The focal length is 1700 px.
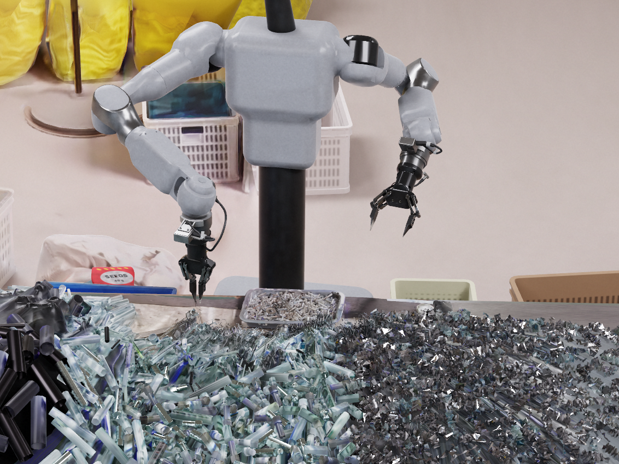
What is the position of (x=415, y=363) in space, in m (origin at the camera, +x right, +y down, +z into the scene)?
(0.247, 0.306, 3.960)

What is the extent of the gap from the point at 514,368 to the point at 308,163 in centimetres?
92.6

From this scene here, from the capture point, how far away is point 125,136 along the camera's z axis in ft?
14.023

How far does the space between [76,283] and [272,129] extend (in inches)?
30.49

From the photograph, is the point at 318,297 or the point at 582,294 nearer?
the point at 318,297

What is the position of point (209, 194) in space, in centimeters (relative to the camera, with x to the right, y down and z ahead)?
(-24.5, -9.1, 416.1)

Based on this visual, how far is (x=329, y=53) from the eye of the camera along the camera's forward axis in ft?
14.465

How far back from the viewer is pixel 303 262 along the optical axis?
478.4 centimetres

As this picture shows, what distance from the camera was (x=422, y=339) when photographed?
406.8 centimetres

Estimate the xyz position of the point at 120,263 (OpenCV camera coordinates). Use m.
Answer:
(-0.577, 0.095, 5.189)

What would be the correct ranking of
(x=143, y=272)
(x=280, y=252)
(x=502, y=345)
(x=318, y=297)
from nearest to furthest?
1. (x=502, y=345)
2. (x=318, y=297)
3. (x=280, y=252)
4. (x=143, y=272)

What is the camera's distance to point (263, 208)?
4686 mm

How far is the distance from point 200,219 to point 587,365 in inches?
39.40

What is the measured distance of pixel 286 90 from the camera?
4453mm

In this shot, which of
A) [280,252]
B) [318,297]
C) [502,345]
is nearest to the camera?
[502,345]

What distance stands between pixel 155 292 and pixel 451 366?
3.893 ft

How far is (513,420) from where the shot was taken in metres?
3.773

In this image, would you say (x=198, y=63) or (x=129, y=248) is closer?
(x=198, y=63)

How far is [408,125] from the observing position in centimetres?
444.3

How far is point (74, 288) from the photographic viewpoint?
4.857 m

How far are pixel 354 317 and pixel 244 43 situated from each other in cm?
76.8

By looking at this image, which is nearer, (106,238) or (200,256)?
(200,256)

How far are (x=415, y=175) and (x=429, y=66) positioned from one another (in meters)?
0.483
